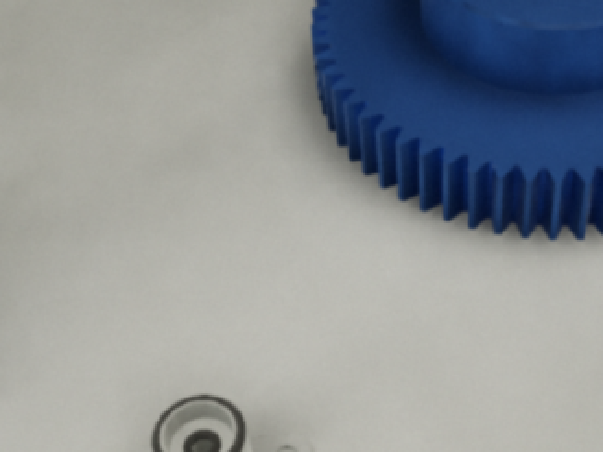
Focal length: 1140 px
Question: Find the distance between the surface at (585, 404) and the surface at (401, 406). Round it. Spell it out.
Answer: two centimetres

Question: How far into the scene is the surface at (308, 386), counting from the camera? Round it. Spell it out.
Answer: twelve centimetres

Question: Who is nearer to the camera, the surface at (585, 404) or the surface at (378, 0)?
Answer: the surface at (585, 404)

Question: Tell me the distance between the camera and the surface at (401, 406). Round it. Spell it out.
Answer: twelve centimetres

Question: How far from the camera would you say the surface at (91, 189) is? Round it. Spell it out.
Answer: fifteen centimetres

